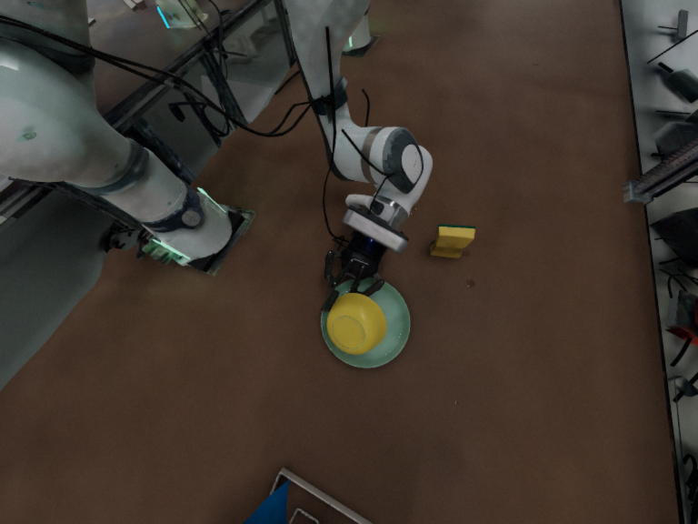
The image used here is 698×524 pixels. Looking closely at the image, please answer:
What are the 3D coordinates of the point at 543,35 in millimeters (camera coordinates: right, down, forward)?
(782, -911, 891)

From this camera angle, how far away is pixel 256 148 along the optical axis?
2.381 feet

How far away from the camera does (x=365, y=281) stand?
1.649ft

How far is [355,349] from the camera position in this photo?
1.308 ft

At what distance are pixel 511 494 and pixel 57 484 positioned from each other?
0.79 m

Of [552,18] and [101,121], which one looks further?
[552,18]

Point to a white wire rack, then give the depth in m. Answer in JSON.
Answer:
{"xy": [331, 502], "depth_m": 0.355}

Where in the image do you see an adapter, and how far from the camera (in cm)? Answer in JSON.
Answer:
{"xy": [682, 82], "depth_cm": 69.7}

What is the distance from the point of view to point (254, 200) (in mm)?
637

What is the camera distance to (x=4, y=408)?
1.490 ft

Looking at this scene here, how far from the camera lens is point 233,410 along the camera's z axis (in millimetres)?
427

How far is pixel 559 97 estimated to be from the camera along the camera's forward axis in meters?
0.73

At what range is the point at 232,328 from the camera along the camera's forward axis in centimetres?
49.1

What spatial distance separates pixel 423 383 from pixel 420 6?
1.60m

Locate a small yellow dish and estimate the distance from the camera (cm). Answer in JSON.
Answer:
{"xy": [351, 327], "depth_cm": 39.2}

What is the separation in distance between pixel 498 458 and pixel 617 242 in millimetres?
547

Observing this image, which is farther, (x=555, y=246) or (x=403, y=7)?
(x=403, y=7)

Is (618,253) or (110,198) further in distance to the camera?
(618,253)

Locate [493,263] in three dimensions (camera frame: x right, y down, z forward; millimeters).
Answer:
(336, 3, 515)

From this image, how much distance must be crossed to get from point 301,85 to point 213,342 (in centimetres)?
94.6
